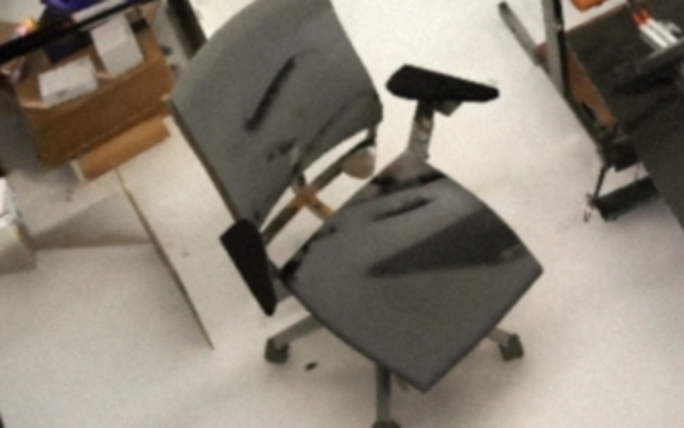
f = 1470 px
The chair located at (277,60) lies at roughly 332 cm from the camera.
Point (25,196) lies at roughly 445 cm from the camera.
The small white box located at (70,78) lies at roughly 427 cm from the camera.
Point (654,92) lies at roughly 334 cm from the camera.
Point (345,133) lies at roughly 357 cm from the camera.
